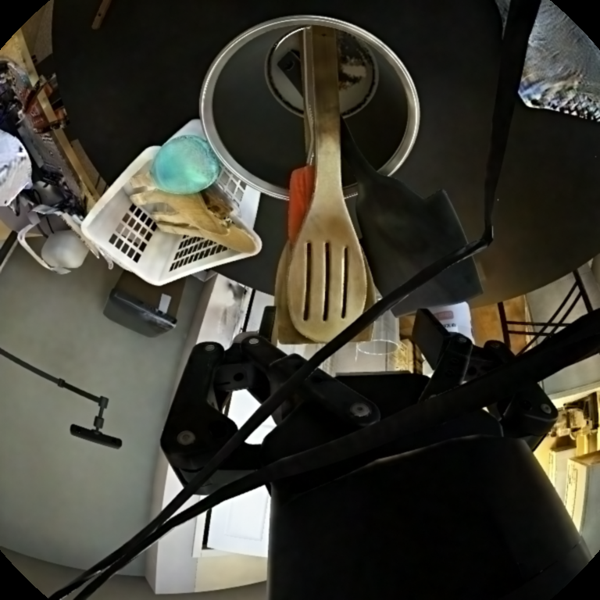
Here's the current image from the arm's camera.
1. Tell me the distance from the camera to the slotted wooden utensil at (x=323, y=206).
18.5 centimeters
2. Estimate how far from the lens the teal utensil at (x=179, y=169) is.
20.4 centimeters
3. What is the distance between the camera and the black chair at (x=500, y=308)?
99.1 centimeters
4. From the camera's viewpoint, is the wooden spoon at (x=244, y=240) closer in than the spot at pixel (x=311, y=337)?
no
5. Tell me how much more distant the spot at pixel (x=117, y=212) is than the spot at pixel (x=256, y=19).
22.9 centimeters
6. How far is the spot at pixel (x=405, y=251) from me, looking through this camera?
18.6 centimeters
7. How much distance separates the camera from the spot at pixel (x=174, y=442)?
6.2 centimeters
